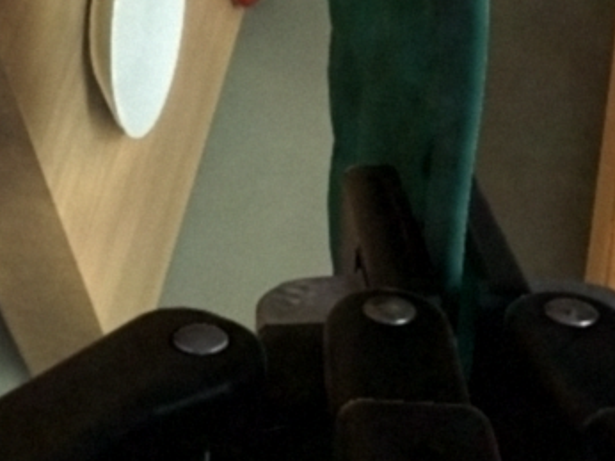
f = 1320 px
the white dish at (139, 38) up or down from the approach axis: down
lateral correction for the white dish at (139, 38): 45 mm to the left
